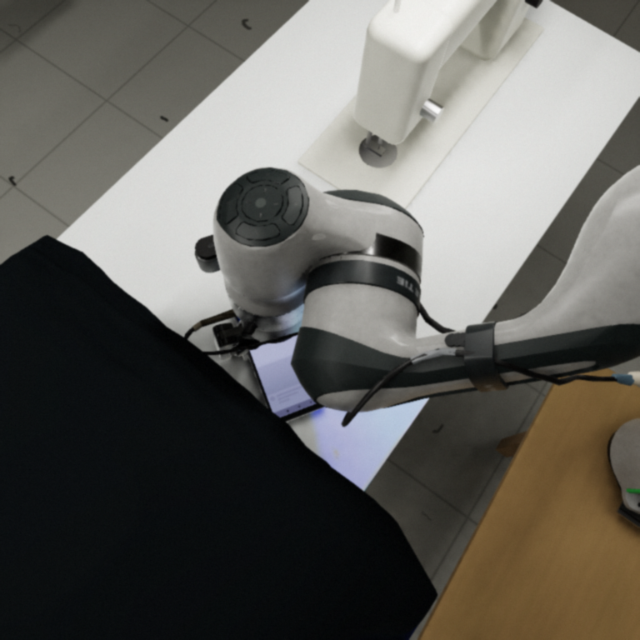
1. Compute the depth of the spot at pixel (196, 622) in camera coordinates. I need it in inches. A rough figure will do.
14
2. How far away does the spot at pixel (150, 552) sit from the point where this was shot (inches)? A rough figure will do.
14
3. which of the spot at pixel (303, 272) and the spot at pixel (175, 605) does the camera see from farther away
spot at pixel (303, 272)
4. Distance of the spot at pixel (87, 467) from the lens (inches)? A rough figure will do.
14
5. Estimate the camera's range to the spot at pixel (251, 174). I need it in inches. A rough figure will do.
17
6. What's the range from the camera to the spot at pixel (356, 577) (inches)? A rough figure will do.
16
